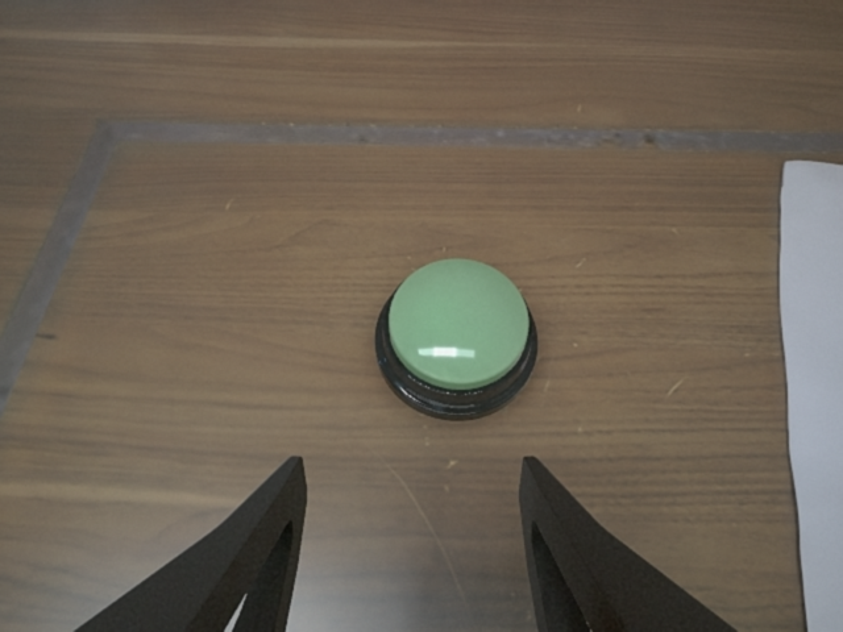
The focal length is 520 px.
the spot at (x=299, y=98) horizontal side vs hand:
Left
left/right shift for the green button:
2.8 centimetres to the right
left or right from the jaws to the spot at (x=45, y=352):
Left
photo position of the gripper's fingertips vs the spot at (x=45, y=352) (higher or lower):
Lower
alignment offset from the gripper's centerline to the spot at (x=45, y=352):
20.7 centimetres to the left, 6.0 centimetres down
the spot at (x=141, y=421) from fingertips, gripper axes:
14.4 centimetres to the left, 8.2 centimetres down, 11.5 centimetres forward
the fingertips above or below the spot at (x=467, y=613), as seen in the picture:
Above
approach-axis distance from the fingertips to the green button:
11.2 centimetres
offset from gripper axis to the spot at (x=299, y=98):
8.7 centimetres to the left, 5.2 centimetres up
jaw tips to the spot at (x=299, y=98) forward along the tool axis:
31.7 centimetres
